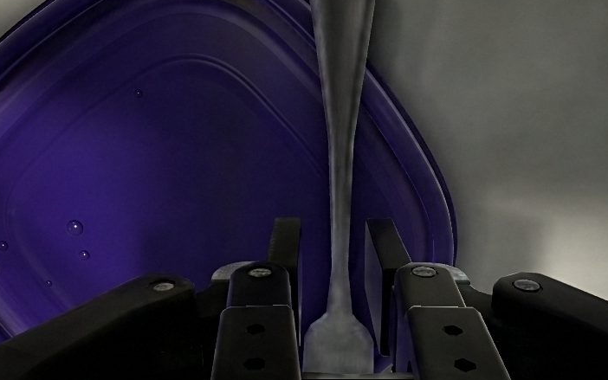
Quick one: depth of the surface at 80,242? Use centimetres. Leave out the unit. 20.0
Quick one: depth of the fork located at 352,16? Use centimetres. Leave out the unit. 16.3
Quick one: depth of the surface at 410,184? Use centimetres. Leave out the unit. 19.4
